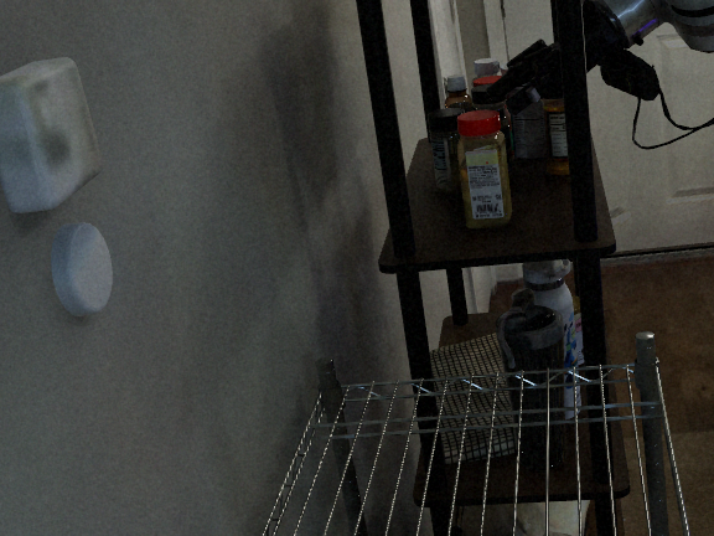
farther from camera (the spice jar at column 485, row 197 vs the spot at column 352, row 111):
spot at column 352, row 111
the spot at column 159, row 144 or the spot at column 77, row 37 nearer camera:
spot at column 77, row 37
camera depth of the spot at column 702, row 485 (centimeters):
257.1
